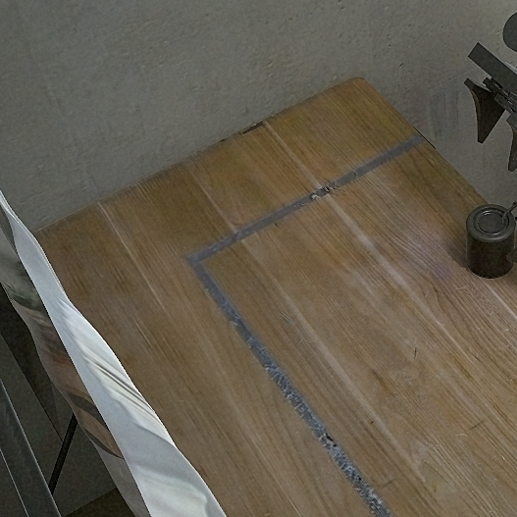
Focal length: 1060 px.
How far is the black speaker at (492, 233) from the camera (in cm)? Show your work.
True size ≈ 12.5 cm
Opposite edges: (477, 275), (503, 206)
Size in pixels = √((503 − 477)² + (275 − 206)²) = 74 px
Depth = focal length × true size ÷ size in pixels = 1060 × 12.5 ÷ 74 = 179.1 cm
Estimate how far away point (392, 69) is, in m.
2.138
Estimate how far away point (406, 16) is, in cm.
206.6
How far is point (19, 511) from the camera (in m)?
2.388
